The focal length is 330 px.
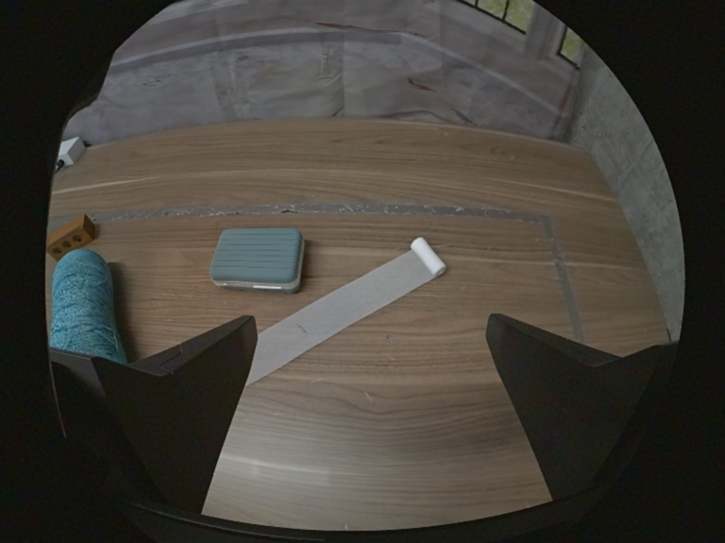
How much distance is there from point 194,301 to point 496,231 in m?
0.453

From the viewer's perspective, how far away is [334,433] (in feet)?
1.067

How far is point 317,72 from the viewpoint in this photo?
20.76 inches

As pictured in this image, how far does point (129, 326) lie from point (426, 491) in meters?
0.442

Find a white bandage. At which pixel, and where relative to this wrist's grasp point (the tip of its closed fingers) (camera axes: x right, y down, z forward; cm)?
(286, 345), offset (-9.5, 6.7, 25.9)

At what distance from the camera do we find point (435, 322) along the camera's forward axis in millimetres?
394

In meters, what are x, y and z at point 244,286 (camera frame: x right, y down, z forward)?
(-0.149, 0.019, 0.395)

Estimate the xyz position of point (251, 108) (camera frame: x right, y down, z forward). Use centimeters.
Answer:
(-23.5, -34.6, 60.4)

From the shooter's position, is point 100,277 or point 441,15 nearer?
point 100,277

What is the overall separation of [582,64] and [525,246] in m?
0.582

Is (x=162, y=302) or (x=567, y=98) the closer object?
(x=162, y=302)

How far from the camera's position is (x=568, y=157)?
0.587 m

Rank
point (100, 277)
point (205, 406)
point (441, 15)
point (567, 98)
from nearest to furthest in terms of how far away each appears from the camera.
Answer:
point (205, 406) < point (100, 277) < point (441, 15) < point (567, 98)

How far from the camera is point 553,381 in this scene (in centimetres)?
7.5

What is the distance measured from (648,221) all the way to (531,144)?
29.6cm

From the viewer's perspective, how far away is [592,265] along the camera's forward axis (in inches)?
17.40

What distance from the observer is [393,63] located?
1.661 feet

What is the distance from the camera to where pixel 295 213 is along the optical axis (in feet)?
1.586

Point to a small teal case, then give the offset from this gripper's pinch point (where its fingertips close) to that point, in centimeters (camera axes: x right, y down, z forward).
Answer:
(270, 270), offset (-11.5, -2.3, 26.5)
